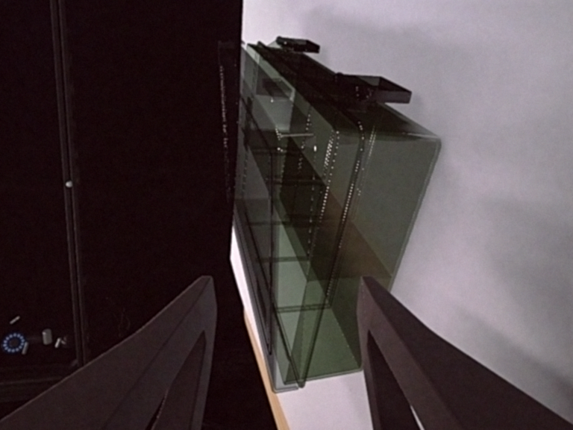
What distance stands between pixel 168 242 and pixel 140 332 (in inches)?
54.11

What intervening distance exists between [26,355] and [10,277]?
0.920 ft

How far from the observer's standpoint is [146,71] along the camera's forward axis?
122.3 centimetres

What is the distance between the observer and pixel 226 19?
1.233 m

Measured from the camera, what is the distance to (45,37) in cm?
112.4

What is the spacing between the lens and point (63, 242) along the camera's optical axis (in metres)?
1.313

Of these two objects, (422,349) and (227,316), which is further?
(227,316)

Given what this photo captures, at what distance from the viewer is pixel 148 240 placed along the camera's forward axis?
1.374 m

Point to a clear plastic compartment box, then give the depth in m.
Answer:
(323, 172), 0.245 m

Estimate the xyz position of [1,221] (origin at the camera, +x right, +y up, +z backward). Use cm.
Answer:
(-90.9, -2.0, -125.7)

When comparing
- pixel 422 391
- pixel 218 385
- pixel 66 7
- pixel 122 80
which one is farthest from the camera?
pixel 218 385

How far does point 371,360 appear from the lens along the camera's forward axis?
0.322 ft

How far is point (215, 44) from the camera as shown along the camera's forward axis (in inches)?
48.08

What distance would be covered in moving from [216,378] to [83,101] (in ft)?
3.350

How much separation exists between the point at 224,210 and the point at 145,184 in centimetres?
27.1

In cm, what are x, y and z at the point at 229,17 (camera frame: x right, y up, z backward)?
(-17.9, 61.8, -123.3)

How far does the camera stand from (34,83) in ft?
3.853

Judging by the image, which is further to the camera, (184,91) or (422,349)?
(184,91)
